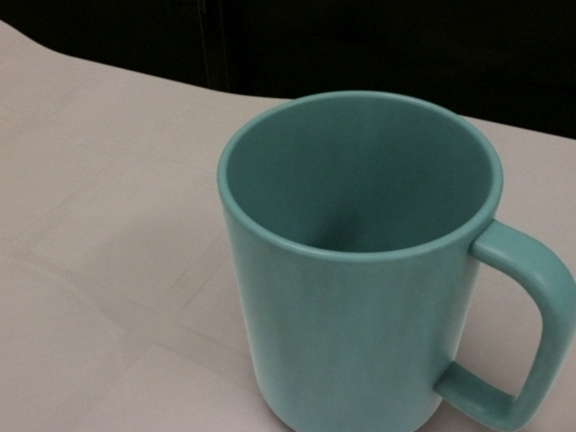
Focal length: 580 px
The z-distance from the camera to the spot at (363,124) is 193 millimeters.
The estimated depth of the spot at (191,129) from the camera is 358 millimeters.
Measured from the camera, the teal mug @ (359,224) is 221 millimeters away.
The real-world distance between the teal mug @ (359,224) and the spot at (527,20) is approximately 373 millimeters.
